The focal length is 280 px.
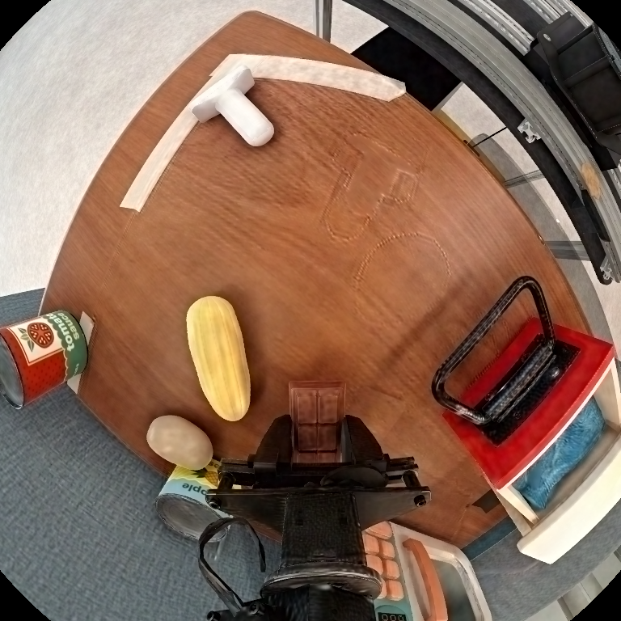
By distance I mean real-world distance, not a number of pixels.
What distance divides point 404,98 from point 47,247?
1.444 metres

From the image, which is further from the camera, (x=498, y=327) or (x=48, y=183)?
(x=48, y=183)

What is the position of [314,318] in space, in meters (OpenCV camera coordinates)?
(0.003, 0.005, 0.184)

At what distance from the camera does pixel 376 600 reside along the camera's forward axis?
4.65 inches

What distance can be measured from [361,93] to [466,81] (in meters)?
0.128

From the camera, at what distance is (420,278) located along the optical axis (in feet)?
0.581

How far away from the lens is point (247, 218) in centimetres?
17.3

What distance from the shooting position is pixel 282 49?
14.5 centimetres

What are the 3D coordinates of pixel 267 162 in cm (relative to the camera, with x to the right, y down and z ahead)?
(-2.9, -9.7, 16.5)

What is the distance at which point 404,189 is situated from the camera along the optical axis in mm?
166

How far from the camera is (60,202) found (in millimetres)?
802

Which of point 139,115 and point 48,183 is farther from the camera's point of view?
point 48,183

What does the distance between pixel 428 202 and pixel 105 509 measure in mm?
349

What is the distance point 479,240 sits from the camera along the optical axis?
0.558 ft

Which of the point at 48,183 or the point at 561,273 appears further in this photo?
the point at 48,183

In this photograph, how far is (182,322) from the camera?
0.615 ft

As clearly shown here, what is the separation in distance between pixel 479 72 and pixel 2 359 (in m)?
0.483

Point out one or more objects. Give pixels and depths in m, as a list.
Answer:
- pale yellow ribbed vegetable [209, 341]: 0.153 m
- beige potato [175, 441]: 0.173 m
- red fronted drawer [546, 373]: 0.133 m
